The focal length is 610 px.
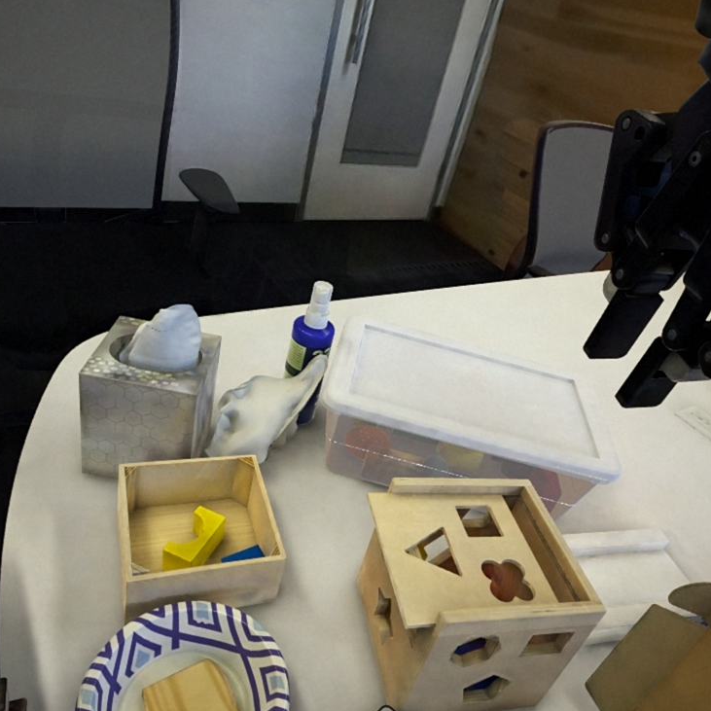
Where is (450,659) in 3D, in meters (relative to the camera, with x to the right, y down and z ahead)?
(0.072, 0.231, 0.462)

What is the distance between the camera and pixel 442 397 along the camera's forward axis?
704 mm

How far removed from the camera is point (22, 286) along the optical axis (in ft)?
3.99

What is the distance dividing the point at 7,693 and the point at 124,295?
3.596 feet

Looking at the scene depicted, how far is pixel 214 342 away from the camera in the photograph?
26.05 inches

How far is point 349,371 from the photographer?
2.277ft

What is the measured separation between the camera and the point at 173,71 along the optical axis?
56.11 inches

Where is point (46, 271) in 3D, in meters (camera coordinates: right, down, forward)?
(-0.644, -0.174, 1.273)

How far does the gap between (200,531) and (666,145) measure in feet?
1.69

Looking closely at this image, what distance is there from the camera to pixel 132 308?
4.171 feet

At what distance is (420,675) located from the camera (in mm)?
461

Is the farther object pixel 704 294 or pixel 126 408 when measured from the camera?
pixel 126 408

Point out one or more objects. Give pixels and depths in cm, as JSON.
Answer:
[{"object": "yellow block", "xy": [210, 524], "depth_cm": 58.1}, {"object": "crumpled white cloth", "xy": [268, 399], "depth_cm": 70.2}, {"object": "blue spray bottle", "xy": [309, 344], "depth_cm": 71.5}, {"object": "wooden shape sorter", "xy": [540, 607], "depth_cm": 45.4}]

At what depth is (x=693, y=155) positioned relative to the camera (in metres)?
0.21

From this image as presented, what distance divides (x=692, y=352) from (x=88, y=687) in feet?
1.47

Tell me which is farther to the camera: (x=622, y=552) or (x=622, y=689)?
(x=622, y=552)

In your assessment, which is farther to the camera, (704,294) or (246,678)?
(246,678)

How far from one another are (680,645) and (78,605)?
49.8 centimetres
